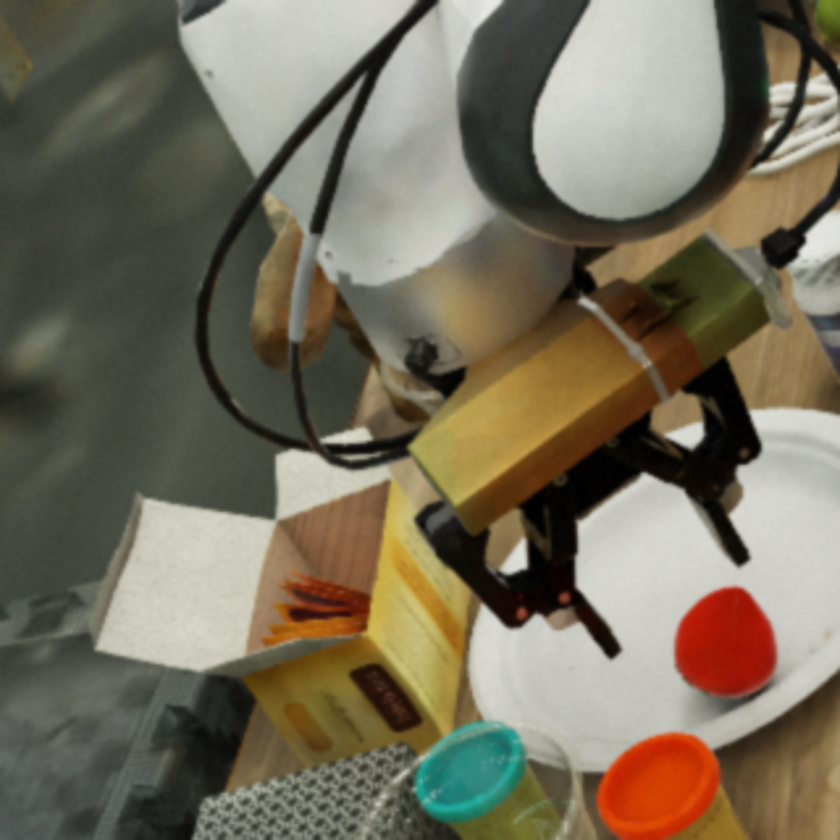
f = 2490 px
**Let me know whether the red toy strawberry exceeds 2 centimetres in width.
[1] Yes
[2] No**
[1]

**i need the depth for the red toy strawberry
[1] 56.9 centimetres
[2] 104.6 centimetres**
[2]

